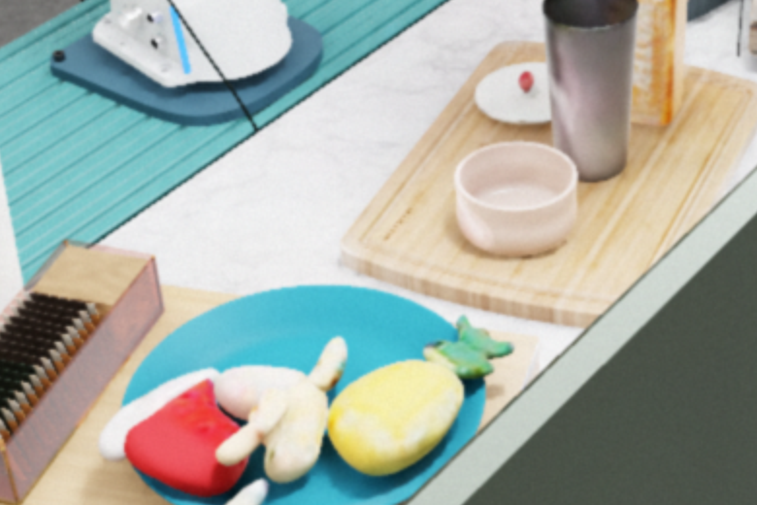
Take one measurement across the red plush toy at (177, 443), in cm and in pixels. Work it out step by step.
Real size ≈ 7.8 cm
Opposite edges: (131, 462), (234, 421)
Size in the image = √((234 - 131)² + (462 - 421)²) = 111 px
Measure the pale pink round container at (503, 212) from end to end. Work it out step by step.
Real size ≈ 10.6 cm
Opposite edges: (456, 199), (576, 199)
Size in the image = 576 - 456 = 120 px
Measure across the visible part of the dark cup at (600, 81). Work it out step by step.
Real size ≈ 7.7 cm
Opposite edges: (547, 81), (632, 81)
Size in the image = 632 - 547 = 85 px
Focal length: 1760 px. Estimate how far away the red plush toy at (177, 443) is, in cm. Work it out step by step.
Distance from the camera = focal length · real size / size in the image = 1760 · 7.8 / 111 = 123.7 cm
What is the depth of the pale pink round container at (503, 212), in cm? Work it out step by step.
Distance from the camera = focal length · real size / size in the image = 1760 · 10.6 / 120 = 155.5 cm
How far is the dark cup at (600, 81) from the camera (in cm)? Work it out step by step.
Distance from the camera = focal length · real size / size in the image = 1760 · 7.7 / 85 = 159.4 cm
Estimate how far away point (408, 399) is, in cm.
118.2
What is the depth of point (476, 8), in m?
1.976
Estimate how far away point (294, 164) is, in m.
1.744
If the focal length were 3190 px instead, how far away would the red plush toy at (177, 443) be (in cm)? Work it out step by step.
Distance from the camera = focal length · real size / size in the image = 3190 · 7.8 / 111 = 224.2 cm
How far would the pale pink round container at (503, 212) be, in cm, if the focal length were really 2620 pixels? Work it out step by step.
Distance from the camera = focal length · real size / size in the image = 2620 · 10.6 / 120 = 231.4 cm
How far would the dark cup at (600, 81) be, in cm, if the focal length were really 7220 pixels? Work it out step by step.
Distance from the camera = focal length · real size / size in the image = 7220 · 7.7 / 85 = 654.0 cm
